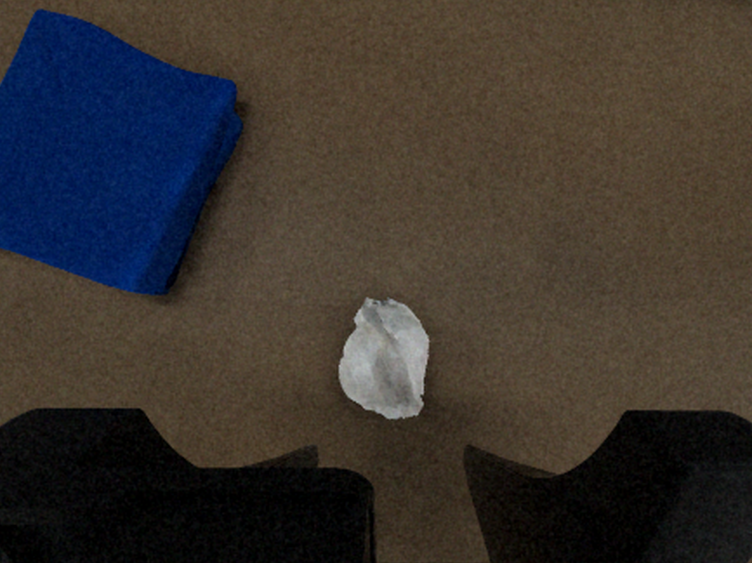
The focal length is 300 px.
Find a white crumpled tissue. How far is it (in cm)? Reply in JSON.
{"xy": [369, 364], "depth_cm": 20.7}
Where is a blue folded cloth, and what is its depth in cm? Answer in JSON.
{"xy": [52, 148], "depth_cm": 22.6}
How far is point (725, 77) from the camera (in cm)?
27.1
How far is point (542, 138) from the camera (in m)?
0.26
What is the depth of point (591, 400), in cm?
23.0
